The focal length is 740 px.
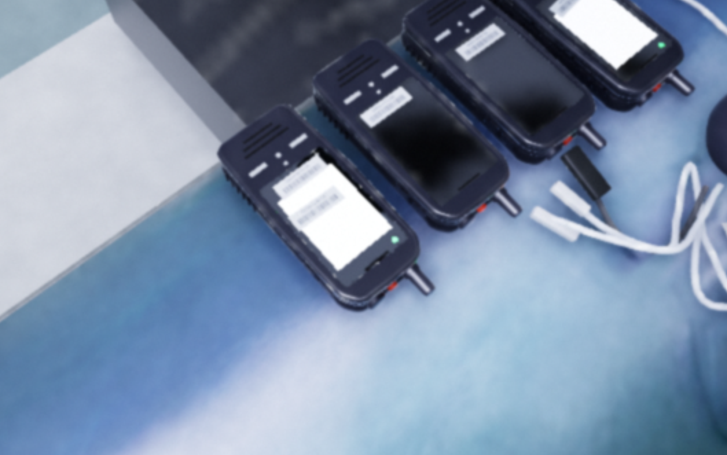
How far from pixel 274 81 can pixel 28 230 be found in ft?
1.768

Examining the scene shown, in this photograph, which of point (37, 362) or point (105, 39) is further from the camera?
point (105, 39)

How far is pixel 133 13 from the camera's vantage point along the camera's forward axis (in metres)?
1.255

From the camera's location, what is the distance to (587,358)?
15.91 inches

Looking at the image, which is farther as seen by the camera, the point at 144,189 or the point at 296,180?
the point at 144,189

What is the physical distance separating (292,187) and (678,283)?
0.225 metres

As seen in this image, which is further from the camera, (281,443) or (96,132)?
(96,132)

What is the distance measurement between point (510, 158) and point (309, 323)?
159 mm

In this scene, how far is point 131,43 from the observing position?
146.9cm

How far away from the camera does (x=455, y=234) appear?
0.430m

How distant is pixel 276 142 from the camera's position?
0.418m

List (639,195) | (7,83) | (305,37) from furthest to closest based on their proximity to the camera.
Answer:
(7,83) > (305,37) > (639,195)

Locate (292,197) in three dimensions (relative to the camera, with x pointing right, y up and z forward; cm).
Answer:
(-3.9, 1.7, 40.4)

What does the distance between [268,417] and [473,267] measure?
14.1 centimetres

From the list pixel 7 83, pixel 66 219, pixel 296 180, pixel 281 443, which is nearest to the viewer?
pixel 281 443

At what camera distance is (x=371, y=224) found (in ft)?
1.311

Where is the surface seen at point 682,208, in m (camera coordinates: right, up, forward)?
(0.184, 0.011, 0.431)

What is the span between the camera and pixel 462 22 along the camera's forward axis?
456 millimetres

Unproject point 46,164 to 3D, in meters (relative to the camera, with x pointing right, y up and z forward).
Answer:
(-0.592, 0.118, 1.356)

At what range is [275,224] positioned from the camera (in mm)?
398

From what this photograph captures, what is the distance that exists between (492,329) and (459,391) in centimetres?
3.9

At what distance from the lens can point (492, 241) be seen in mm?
429

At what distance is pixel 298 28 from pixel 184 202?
822mm
